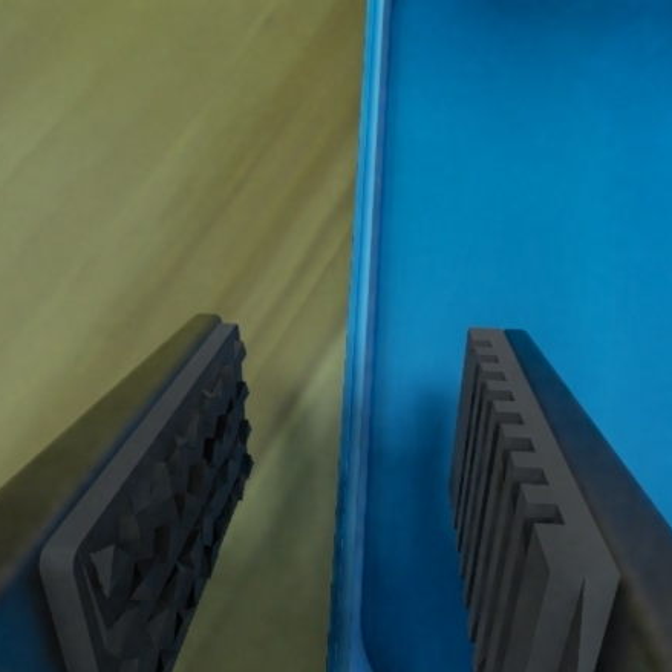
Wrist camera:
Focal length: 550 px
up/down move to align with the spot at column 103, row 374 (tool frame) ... down by 1.9 centimeters
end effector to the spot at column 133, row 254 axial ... 6.7 centimeters
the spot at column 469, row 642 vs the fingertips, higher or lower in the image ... lower
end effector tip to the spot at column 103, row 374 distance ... 7.9 centimeters
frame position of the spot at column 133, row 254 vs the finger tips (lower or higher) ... higher
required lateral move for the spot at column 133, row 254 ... left
